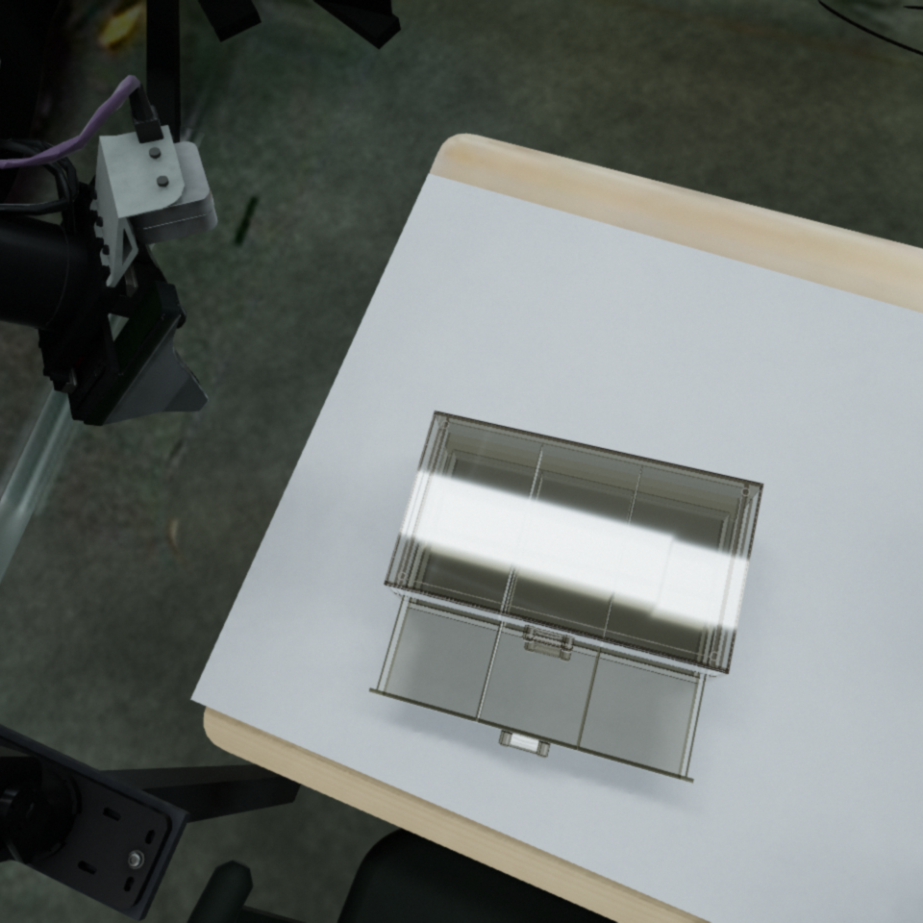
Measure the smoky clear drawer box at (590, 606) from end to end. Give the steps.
True span ≈ 23.7 cm
Opposite edges: (390, 562), (735, 638)
Span in pixels = √((735 - 390)² + (638 - 562)²) = 353 px
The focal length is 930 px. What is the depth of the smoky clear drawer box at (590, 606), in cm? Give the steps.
Distance = focal length · true span / span in pixels = 930 · 23.7 / 353 = 62.4 cm
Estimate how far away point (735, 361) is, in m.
0.779
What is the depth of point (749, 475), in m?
0.749
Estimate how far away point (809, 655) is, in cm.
70.3
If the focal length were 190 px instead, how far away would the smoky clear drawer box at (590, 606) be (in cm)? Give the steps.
Distance = focal length · true span / span in pixels = 190 · 23.7 / 353 = 12.8 cm
